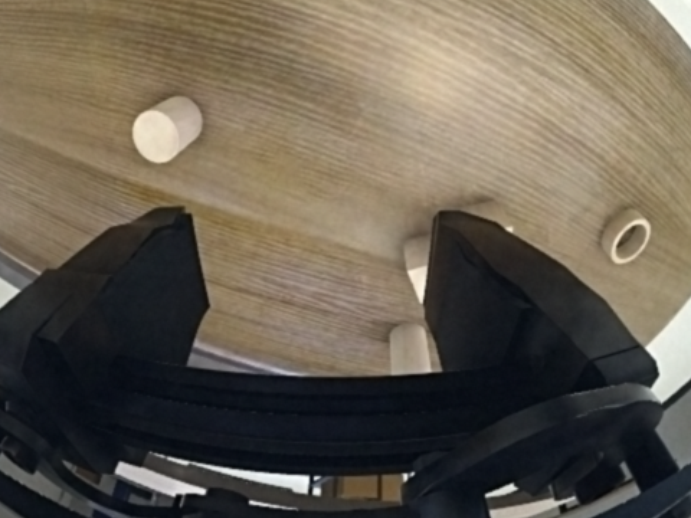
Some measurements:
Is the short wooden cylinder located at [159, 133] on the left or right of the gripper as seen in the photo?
Left.
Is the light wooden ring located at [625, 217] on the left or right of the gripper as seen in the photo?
Right.
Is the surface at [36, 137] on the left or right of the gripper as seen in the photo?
Left.
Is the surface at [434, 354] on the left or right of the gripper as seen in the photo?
Right.
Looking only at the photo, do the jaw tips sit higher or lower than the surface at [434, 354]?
Higher.
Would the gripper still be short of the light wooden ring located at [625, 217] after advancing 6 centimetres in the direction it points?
Yes.
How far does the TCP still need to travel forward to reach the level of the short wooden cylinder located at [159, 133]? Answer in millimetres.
~89 millimetres.
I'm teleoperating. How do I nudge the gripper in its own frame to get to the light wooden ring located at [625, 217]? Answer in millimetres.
211 millimetres right, 34 millimetres down and 105 millimetres forward.
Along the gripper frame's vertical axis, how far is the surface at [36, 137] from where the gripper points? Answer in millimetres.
23 millimetres up.
